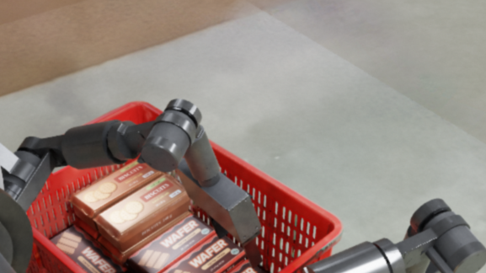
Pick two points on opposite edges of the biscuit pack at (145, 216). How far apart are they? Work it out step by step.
Real size ≈ 9.8 cm
Edge pixels: (131, 193), (155, 231)
Apparent size = √((155 − 131)² + (231 − 193)²) = 45 px
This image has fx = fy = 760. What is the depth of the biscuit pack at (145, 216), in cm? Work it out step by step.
Distance = focal length × real size ÷ apparent size = 760 × 9.8 ÷ 45 = 165.5 cm
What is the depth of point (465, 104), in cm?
280.0
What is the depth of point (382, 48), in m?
3.147
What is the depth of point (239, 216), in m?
1.215
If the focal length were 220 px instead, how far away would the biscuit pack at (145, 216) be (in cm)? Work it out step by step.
Distance = focal length × real size ÷ apparent size = 220 × 9.8 ÷ 45 = 47.9 cm
